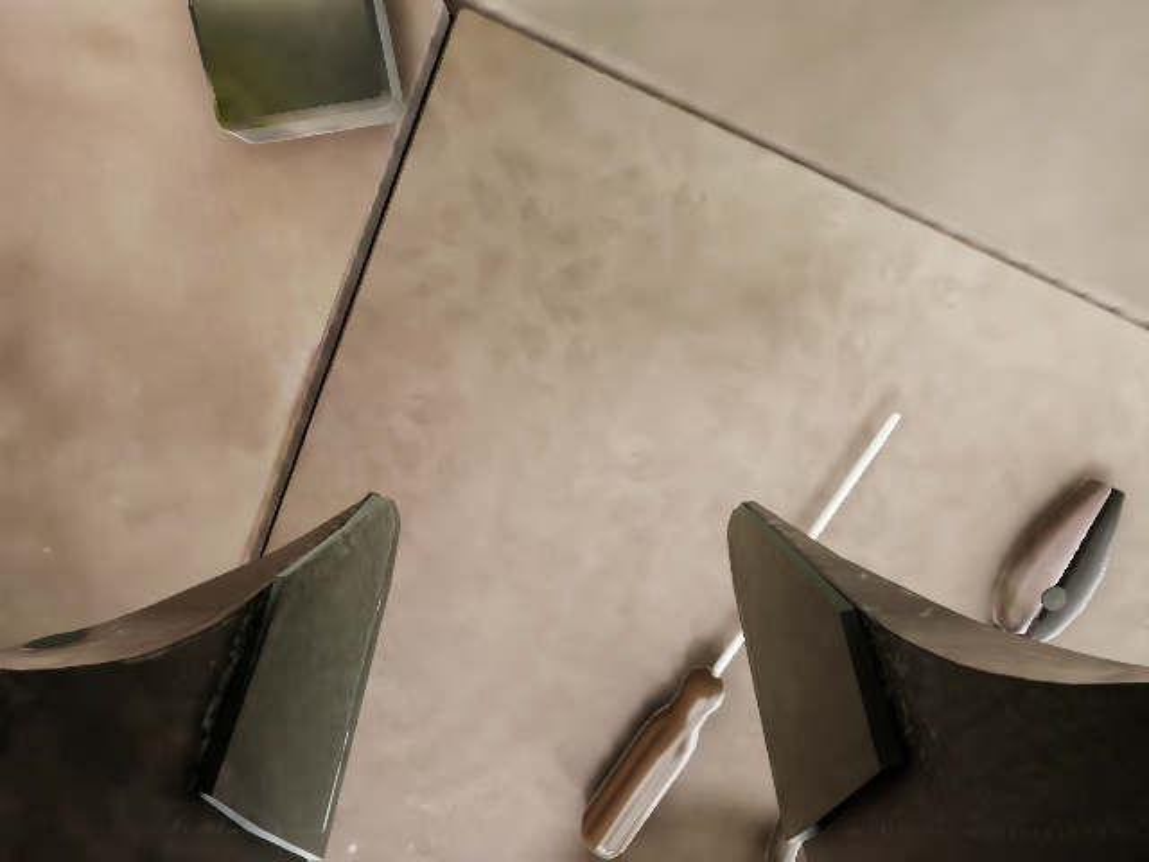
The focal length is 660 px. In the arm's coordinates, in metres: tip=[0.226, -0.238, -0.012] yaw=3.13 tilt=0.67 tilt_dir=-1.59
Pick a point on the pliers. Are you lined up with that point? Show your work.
Pliers: pixel (1031, 607)
Where the gripper would land if lowered straight down: (560, 434)
Gap right in the image ≈ 0.151 m
Gap up in the image ≈ -0.051 m
Image right, in the arm's axes = (cos(yaw), sin(yaw)) = (cos(3.13), sin(3.13)) = (-1.000, 0.012)
Image up, in the arm's axes = (-sin(yaw), cos(yaw)) = (-0.012, -1.000)
Move = gap right × image right + gap up × image up = 0.151 × (-1.000, 0.012) + (-0.051) × (-0.012, -1.000) = (-0.150, 0.053) m
New position = tip + move = (0.226, -0.238) + (-0.150, 0.053) = (0.076, -0.185) m
Length of the move = √((-0.150)² + 0.053²) = 0.159 m
Lined up (within 0.02 m)? 0.159 ≥ 0.02, so no
